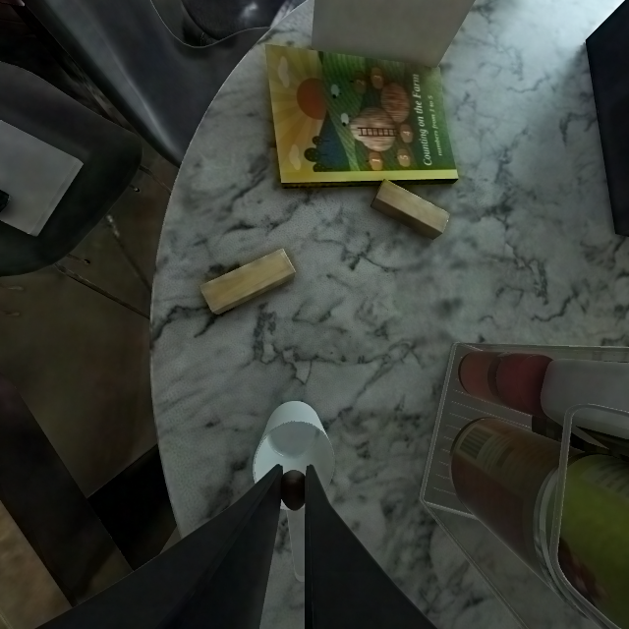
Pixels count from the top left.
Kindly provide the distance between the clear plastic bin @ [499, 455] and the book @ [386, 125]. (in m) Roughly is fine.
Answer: That's roughly 0.30 meters.
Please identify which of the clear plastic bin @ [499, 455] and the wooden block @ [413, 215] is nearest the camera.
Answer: Should be the clear plastic bin.
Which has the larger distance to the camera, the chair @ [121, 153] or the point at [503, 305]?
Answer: The chair @ [121, 153] is further away.
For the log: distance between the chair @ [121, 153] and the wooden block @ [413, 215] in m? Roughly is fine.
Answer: About 0.68 meters, straight-line.
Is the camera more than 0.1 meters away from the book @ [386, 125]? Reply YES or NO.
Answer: YES.
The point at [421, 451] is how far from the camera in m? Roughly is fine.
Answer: That's 0.17 meters.
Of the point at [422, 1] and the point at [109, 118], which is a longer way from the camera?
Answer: The point at [109, 118] lies farther out.
